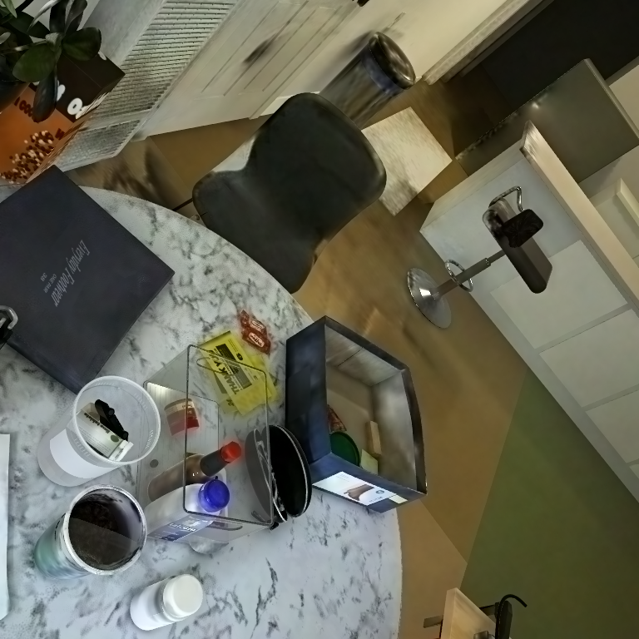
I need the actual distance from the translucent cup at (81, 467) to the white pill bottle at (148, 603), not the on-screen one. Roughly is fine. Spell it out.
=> Eight inches.
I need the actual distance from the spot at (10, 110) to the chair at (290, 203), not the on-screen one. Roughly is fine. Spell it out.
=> Forty-four inches.
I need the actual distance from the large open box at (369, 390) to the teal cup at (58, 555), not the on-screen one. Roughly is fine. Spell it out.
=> Thirty-three inches.
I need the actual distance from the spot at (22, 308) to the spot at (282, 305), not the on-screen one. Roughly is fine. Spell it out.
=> Twenty-three inches.
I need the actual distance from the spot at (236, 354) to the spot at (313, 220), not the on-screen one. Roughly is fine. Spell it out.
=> Forty-one inches.
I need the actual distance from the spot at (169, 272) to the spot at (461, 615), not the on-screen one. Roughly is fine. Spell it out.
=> Thirty-four inches.
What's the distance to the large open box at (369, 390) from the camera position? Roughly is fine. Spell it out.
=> Fifty-five inches.
